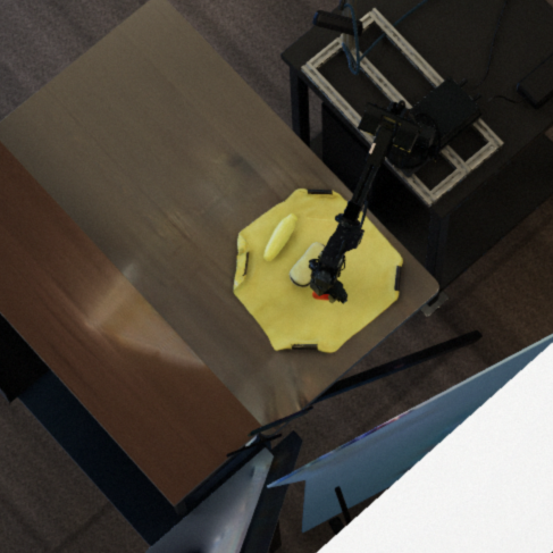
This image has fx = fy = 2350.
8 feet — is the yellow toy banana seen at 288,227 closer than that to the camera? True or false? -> false
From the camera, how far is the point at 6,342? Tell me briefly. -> About 14.8 feet.
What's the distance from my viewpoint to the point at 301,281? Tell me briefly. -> 14.6 feet or so.
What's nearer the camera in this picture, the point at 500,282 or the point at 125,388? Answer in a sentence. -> The point at 125,388 sits closer.
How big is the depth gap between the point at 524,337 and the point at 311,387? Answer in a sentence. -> The point at 524,337 is 2.6 feet farther back.
